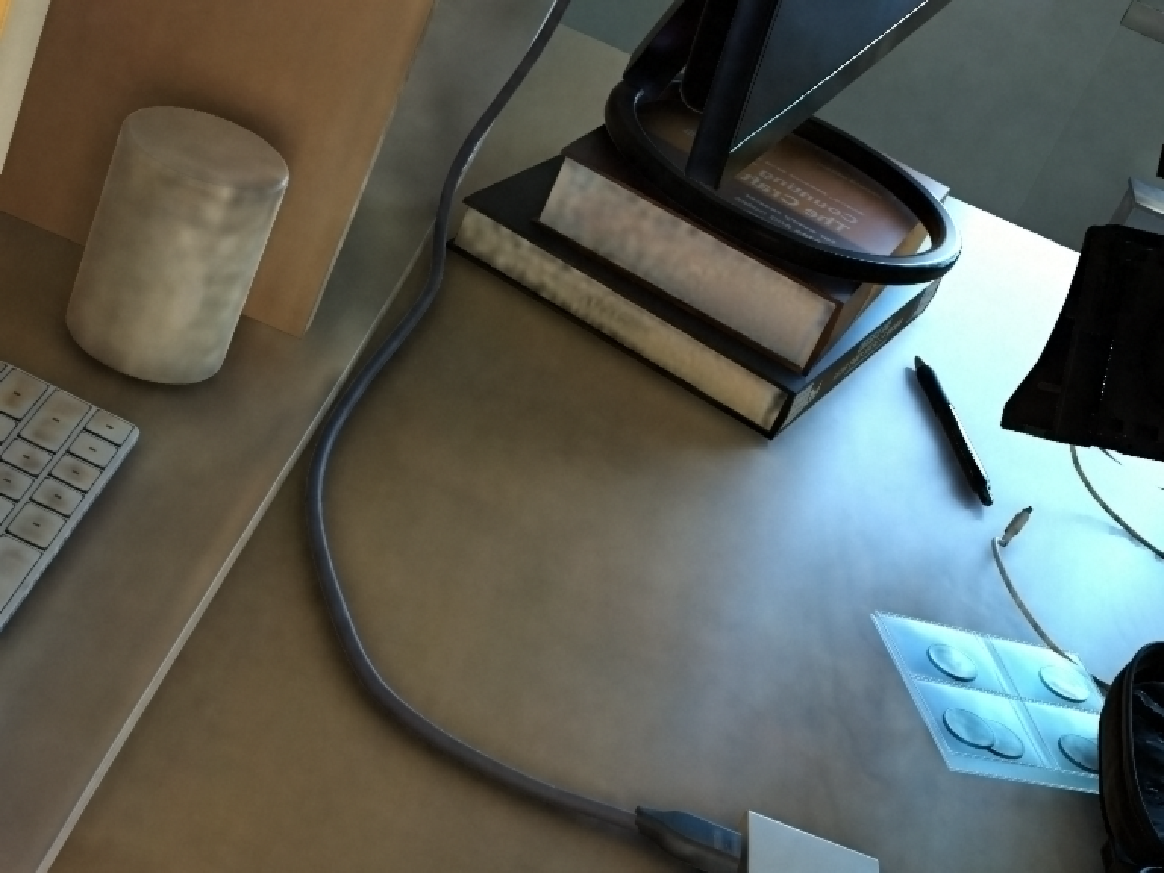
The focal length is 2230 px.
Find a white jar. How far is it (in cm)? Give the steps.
Position in the image: (212, 211)
Endpoints: (131, 375), (217, 116)
Size in the image = sqrt((217 - 131)^2 + (375 - 116)^2) = 273 px
Real size: about 10.7 cm
Depth = focal length * real size / size in the image = 2230 * 10.7 / 273 = 87.4 cm
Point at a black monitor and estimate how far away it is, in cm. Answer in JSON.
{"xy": [793, 61], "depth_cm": 93.1}
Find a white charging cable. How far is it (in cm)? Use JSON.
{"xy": [1014, 525], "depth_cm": 109.2}
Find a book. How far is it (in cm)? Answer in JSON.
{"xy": [693, 341], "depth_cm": 108.9}
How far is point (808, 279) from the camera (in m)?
1.08
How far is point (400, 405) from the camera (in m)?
0.97
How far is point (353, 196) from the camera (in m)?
0.92
